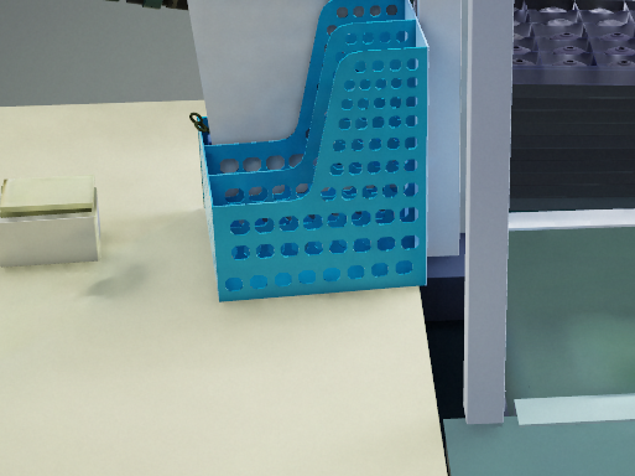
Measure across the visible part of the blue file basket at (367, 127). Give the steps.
Physical size ≈ 28.4 cm
Edge pixels: (310, 55), (329, 293)
Apparent size = √((329 - 310)² + (293 - 55)²) = 239 px
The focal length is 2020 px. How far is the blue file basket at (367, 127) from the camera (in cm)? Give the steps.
Distance = focal length · physical size / apparent size = 2020 · 28.4 / 239 = 240.0 cm
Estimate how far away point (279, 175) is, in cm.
237.8
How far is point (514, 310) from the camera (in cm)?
237.4
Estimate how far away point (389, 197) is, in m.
2.33
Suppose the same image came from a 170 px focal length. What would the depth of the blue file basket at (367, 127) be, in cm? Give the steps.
Distance = focal length · physical size / apparent size = 170 · 28.4 / 239 = 20.2 cm
